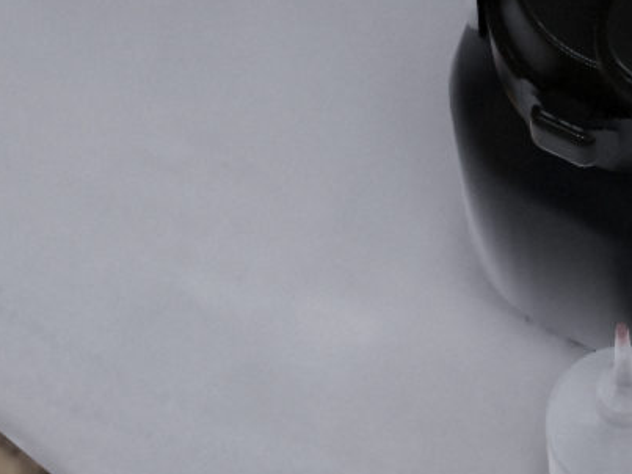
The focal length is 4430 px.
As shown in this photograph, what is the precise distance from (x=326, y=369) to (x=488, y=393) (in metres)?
0.05

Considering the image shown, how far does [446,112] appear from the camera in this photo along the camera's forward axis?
135.4 centimetres

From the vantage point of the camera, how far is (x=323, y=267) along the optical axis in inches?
52.65

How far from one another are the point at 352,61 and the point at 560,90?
0.631ft

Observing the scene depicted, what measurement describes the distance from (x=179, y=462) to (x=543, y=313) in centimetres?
11.7

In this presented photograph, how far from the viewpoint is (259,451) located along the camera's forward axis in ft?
4.32

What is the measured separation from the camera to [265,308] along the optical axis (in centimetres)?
133.3

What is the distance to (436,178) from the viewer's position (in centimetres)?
134.6

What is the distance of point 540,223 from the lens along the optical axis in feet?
4.07

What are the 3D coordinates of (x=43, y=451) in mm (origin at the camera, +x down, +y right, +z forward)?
(64, -81, 1320)

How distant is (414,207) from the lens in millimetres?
1343

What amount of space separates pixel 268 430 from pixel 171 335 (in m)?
0.04

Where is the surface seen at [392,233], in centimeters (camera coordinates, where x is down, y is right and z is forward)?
(-0.1, 2.3, 134.0)

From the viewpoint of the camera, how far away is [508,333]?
4.350 ft
